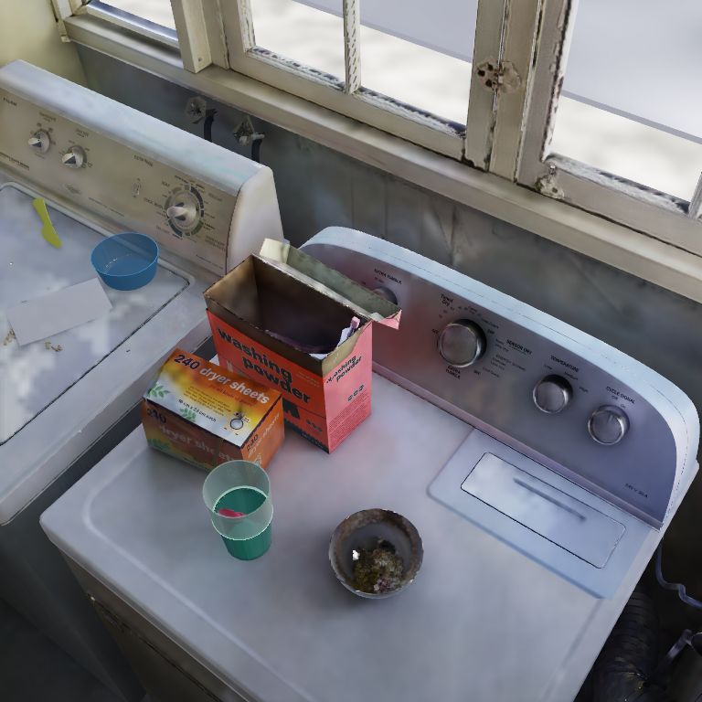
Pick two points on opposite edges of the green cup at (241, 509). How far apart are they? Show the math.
True size ≈ 8.0 cm
Edge pixels: (212, 520), (271, 500)
Size in pixels = √((271 − 212)² + (520 − 500)²) = 62 px
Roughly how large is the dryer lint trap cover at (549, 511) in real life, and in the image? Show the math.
True size ≈ 21.9 cm
Edge pixels: (474, 468), (612, 548)
Size in pixels = √((612 − 474)² + (548 − 468)²) = 160 px
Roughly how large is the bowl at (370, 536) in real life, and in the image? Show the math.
True size ≈ 12.3 cm
Edge pixels: (333, 532), (417, 573)
Size in pixels = √((417 − 333)² + (573 − 532)²) = 93 px
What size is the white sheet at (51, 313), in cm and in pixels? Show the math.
True size ≈ 16.6 cm
Edge pixels: (12, 328), (105, 294)
Size in pixels = √((105 − 12)² + (328 − 294)²) = 99 px
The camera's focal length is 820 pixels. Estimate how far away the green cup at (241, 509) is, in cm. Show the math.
Depth = focal length × true size / size in pixels = 820 × 8.0 / 62 = 105.8 cm
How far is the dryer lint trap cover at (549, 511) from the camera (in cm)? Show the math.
Depth = focal length × true size / size in pixels = 820 × 21.9 / 160 = 112.2 cm
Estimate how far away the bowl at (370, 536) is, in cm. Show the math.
Depth = focal length × true size / size in pixels = 820 × 12.3 / 93 = 108.5 cm
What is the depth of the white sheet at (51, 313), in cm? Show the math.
Depth = focal length × true size / size in pixels = 820 × 16.6 / 99 = 137.5 cm
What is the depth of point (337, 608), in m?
1.082
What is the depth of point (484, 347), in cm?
121.0
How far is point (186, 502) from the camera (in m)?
1.191
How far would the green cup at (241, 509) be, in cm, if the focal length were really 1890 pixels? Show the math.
Depth = focal length × true size / size in pixels = 1890 × 8.0 / 62 = 243.9 cm
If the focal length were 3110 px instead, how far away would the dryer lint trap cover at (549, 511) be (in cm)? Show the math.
Depth = focal length × true size / size in pixels = 3110 × 21.9 / 160 = 425.7 cm
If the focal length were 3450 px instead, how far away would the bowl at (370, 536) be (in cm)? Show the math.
Depth = focal length × true size / size in pixels = 3450 × 12.3 / 93 = 456.3 cm
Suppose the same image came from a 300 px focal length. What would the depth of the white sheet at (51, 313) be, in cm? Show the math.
Depth = focal length × true size / size in pixels = 300 × 16.6 / 99 = 50.3 cm
